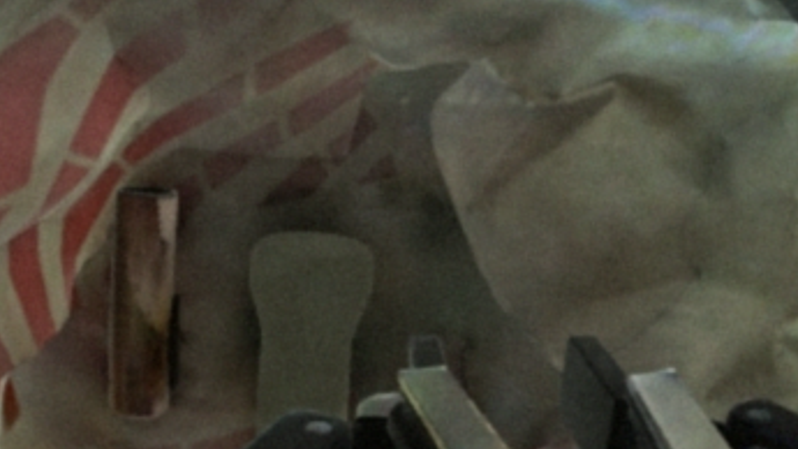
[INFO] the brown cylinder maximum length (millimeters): 94
